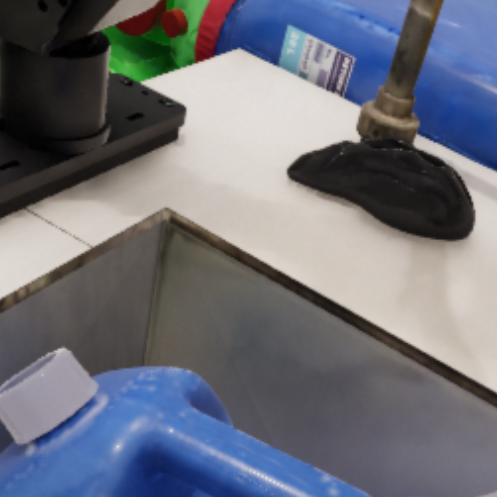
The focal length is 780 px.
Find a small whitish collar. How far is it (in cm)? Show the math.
Location: (66, 381)
Endpoints: (4, 423), (83, 367)
Apparent span = √((83 − 4)² + (423 − 367)²) = 97 px
Real span ≈ 4.0 cm
Depth = focal length × real span / apparent span = 780 × 4.0 / 97 = 32.2 cm
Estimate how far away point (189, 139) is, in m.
0.57
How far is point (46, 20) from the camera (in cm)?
40.8
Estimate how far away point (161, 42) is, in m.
1.35
